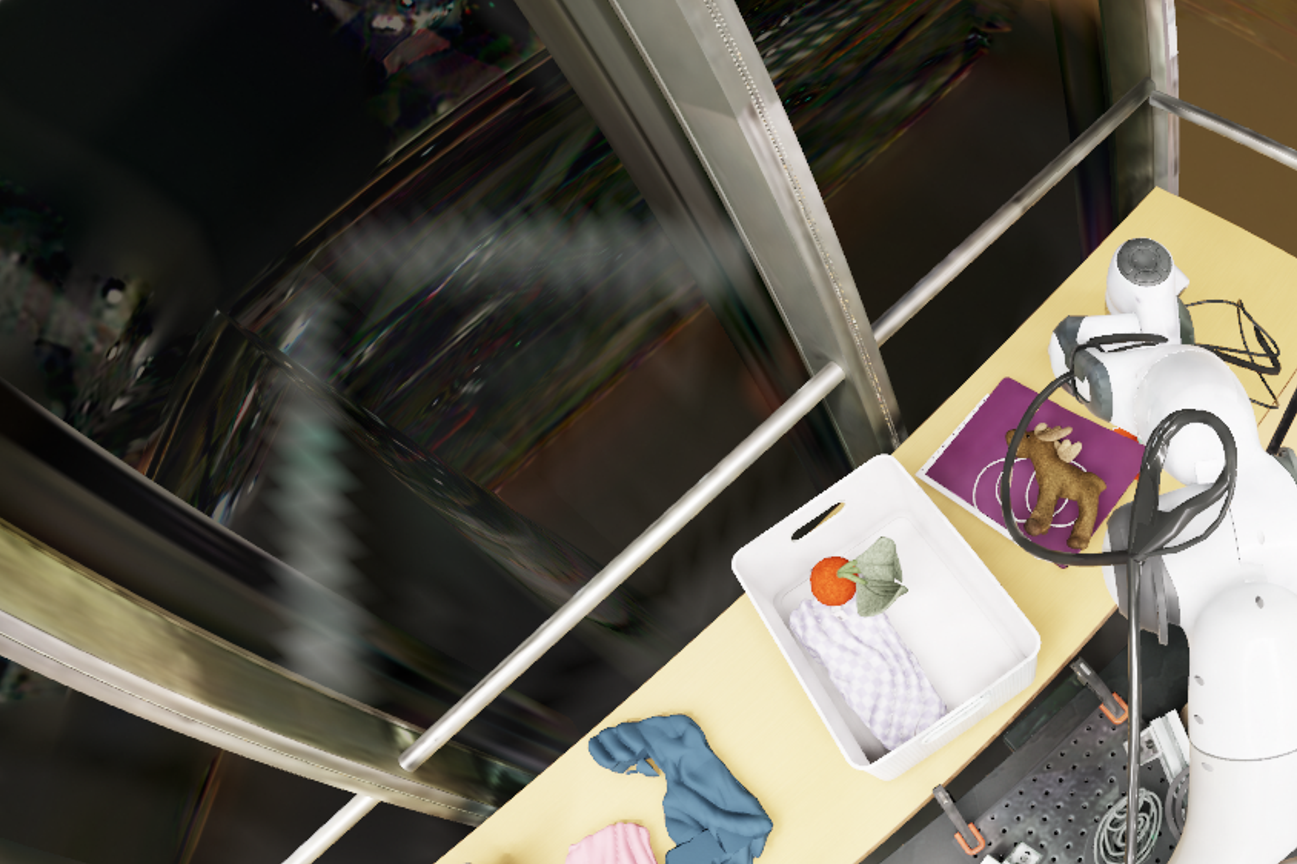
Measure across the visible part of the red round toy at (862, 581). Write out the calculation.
Real size ~ 12.9 cm
Opposite edges: (817, 599), (901, 567)
Size in the image = sqrt((901 - 817)**2 + (599 - 567)**2) = 90 px
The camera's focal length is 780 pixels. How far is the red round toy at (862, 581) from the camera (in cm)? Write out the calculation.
Depth = focal length * real size / size in the image = 780 * 12.9 / 90 = 111.8 cm
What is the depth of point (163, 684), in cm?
82.4
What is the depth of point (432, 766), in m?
1.30
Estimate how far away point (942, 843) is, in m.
0.95
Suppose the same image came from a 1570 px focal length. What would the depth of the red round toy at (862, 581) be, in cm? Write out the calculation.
Depth = focal length * real size / size in the image = 1570 * 12.9 / 90 = 225.0 cm
